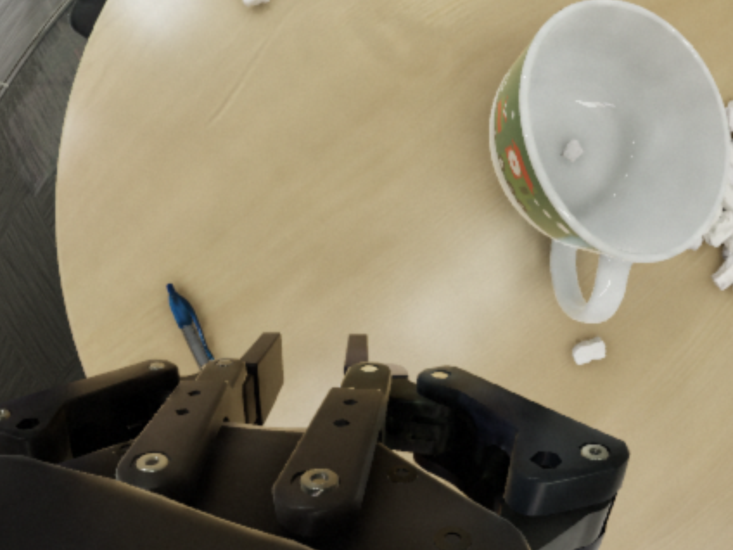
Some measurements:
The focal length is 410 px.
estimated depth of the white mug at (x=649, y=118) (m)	0.190
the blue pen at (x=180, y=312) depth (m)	0.239
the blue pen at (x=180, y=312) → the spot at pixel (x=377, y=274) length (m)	0.127
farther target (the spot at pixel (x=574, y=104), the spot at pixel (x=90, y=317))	spot at pixel (x=90, y=317)
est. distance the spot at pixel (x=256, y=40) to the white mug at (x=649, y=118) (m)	0.249
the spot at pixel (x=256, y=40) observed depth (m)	0.222
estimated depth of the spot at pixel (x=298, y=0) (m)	0.217
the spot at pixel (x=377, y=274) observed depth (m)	0.241
